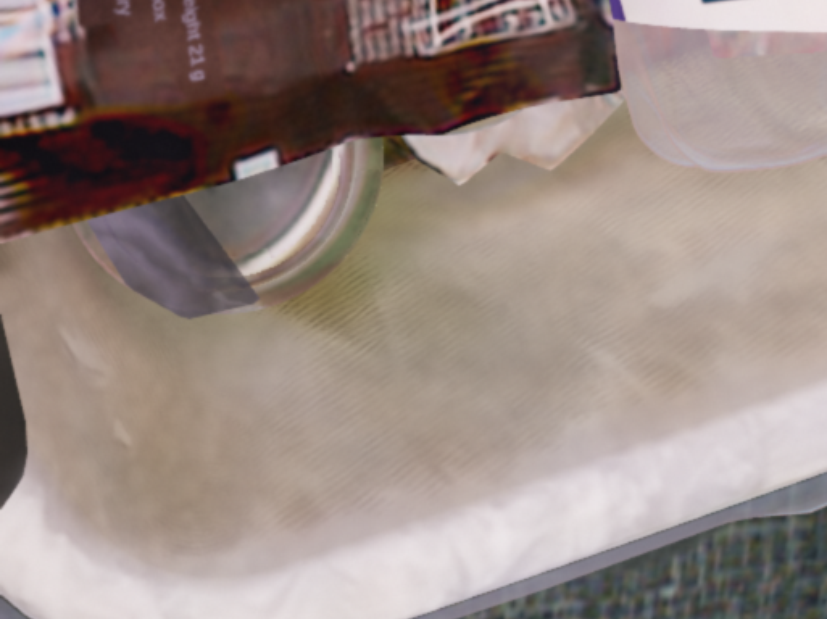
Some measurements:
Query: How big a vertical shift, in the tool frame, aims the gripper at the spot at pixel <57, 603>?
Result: 94 mm down.
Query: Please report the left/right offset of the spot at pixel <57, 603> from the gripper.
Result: 82 mm left.
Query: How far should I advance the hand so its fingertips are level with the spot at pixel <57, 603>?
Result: 89 mm.
